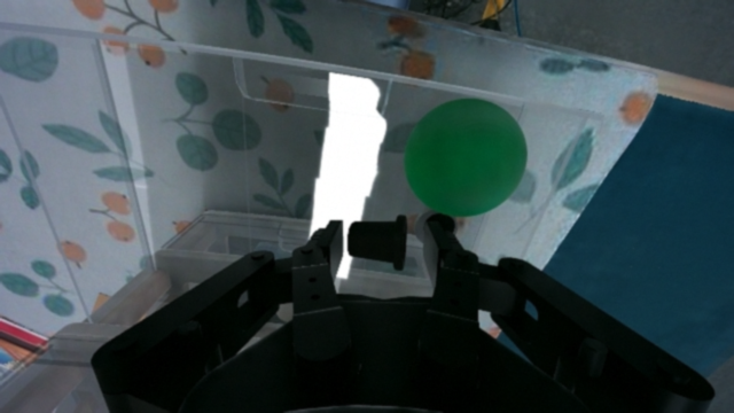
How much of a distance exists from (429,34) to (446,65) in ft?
0.075

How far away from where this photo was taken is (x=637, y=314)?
0.950 ft

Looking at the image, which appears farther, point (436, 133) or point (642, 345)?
point (436, 133)

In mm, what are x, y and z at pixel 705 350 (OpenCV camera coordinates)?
(377, 160, 310)

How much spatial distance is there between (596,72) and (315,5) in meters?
0.195

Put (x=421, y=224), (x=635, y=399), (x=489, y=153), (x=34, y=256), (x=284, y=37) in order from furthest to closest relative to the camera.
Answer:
(x=34, y=256) > (x=284, y=37) > (x=421, y=224) > (x=489, y=153) > (x=635, y=399)

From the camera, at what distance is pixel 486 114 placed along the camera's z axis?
102 millimetres

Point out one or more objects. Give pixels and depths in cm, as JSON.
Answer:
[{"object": "green ball", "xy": [446, 153], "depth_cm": 10.2}]

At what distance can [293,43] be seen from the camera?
0.187 meters

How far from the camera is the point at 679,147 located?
21.6 cm

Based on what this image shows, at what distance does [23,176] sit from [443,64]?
1.144 ft

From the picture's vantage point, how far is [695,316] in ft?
0.949

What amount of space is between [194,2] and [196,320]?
201 mm

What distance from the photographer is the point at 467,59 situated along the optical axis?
18.9 centimetres

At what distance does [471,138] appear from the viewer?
0.099 meters

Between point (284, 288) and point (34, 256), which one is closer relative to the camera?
point (284, 288)

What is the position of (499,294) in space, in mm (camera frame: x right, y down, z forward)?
(49, 33, 104)

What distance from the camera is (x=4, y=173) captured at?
232 mm
